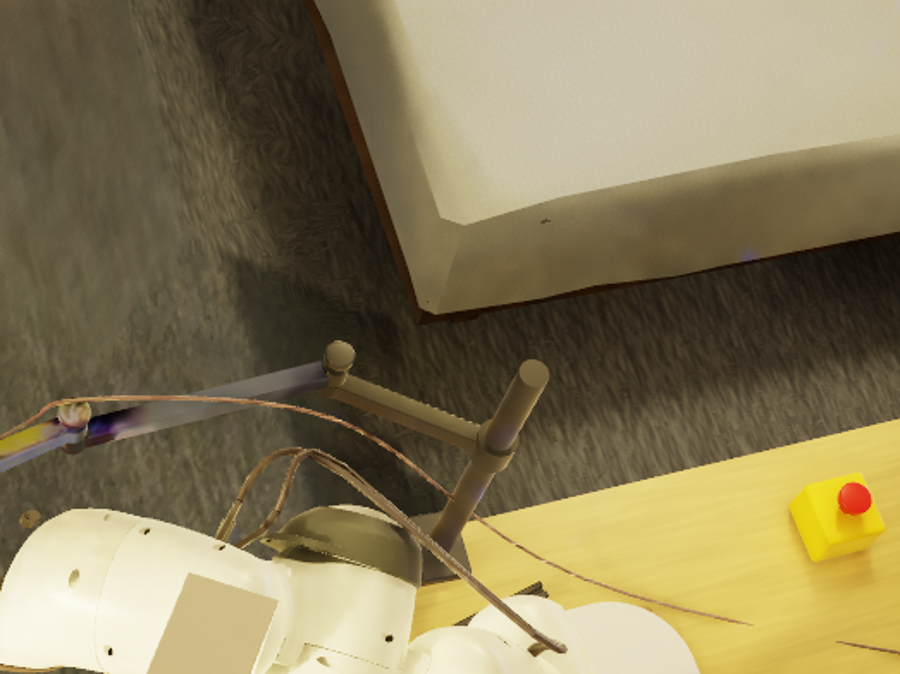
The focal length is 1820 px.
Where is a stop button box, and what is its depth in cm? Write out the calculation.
Pixel: (835, 514)
Endpoints: (822, 481), (851, 551)
Size in pixels = √((851 - 822)² + (551 - 481)²) = 76 px
True size ≈ 9.1 cm
Distance from the camera = focal length × true size / size in pixels = 1820 × 9.1 / 76 = 217.9 cm
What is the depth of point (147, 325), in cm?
299.1
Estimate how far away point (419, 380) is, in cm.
307.1
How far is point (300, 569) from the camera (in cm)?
127.0
